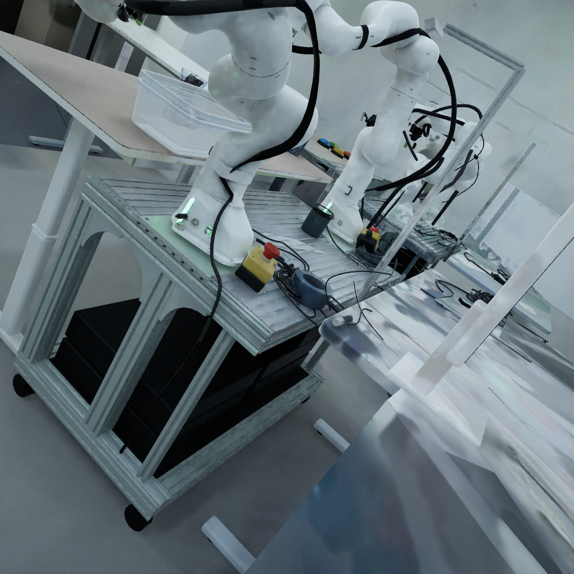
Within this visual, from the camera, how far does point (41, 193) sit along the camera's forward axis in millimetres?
2510

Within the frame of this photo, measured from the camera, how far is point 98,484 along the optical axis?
4.428ft

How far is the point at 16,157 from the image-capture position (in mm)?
2690

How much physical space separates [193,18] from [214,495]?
1.31m

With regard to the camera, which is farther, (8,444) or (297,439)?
(297,439)

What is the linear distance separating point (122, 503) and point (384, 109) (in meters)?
1.49

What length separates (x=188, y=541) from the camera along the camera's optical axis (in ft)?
4.42

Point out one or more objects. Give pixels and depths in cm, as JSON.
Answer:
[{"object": "pen cup", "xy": [316, 222], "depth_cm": 171.2}, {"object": "emergency stop button", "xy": [255, 274], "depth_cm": 110.1}, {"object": "clear plastic container", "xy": [184, 139], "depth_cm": 116.5}]

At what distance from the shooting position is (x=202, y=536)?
138.3cm

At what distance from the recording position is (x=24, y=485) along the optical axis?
1242mm

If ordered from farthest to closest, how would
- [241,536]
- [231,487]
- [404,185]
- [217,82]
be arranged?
[404,185] > [231,487] > [241,536] > [217,82]

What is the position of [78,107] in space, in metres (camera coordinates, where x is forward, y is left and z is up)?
(1.100, 0.468, 0.402)

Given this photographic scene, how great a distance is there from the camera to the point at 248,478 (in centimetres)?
164.7

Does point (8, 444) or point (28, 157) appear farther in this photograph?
point (28, 157)

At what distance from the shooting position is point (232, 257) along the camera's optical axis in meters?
1.13

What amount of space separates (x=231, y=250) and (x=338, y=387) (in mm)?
1520

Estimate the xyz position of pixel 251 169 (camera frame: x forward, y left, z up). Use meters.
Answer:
(1.096, 0.078, 0.264)

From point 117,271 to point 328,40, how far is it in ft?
4.76
